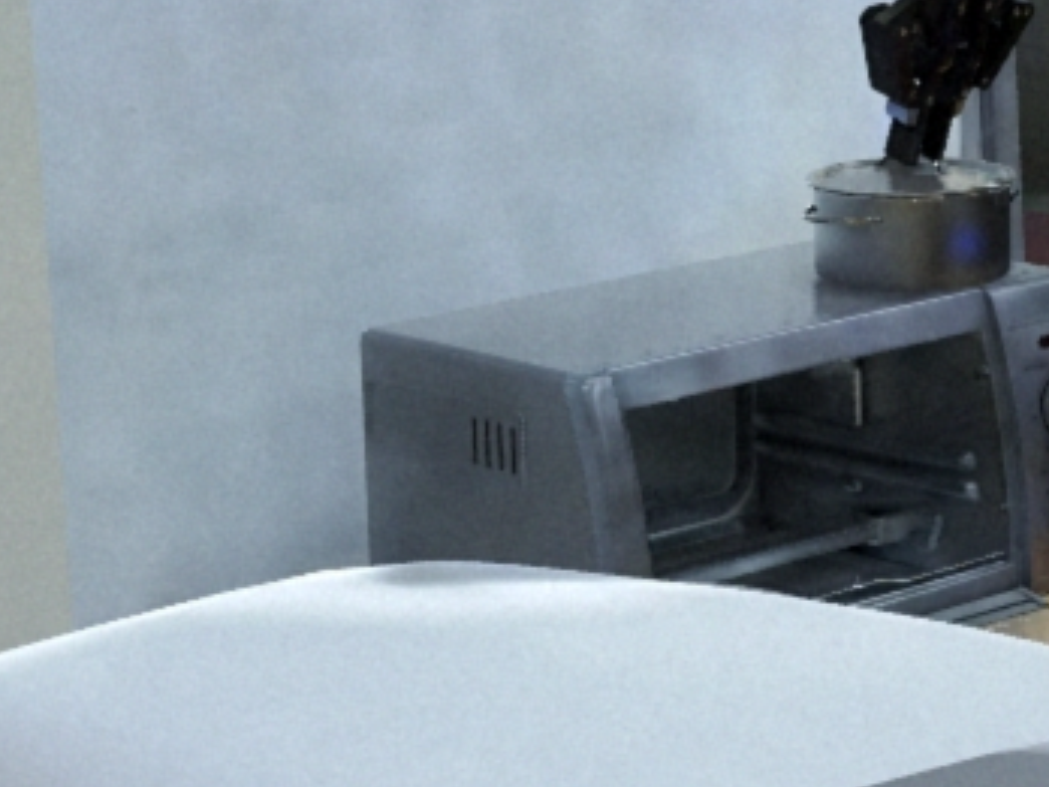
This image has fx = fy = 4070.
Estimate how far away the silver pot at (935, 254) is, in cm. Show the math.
True size ≈ 11.3 cm
Opposite edges: (814, 239), (1009, 236)
Size in pixels = √((1009 - 814)² + (239 - 236)²) = 195 px
Distance from the camera = focal length × true size / size in pixels = 4070 × 11.3 / 195 = 235.9 cm
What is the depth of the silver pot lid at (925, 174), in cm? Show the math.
True size ≈ 12.3 cm
Opposite edges: (805, 174), (1015, 174)
Size in pixels = 1015 - 805 = 210 px
Distance from the camera = focal length × true size / size in pixels = 4070 × 12.3 / 210 = 238.4 cm
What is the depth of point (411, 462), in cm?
226.0
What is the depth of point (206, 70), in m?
2.306
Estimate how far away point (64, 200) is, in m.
2.240
